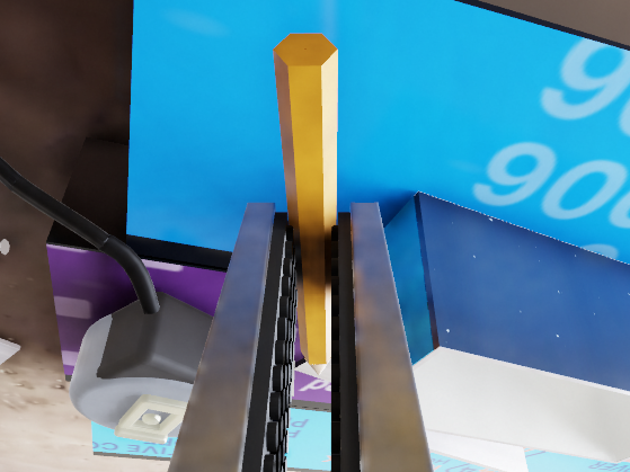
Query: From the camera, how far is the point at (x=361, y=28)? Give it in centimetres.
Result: About 10.5 centimetres
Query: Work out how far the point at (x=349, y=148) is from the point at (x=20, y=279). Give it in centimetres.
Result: About 18.6 centimetres
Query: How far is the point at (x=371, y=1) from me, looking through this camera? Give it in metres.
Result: About 0.100 metres
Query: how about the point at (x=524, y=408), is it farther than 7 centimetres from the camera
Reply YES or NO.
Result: YES
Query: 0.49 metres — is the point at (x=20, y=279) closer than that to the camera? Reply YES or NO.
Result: YES
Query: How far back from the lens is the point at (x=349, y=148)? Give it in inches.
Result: About 5.0 inches
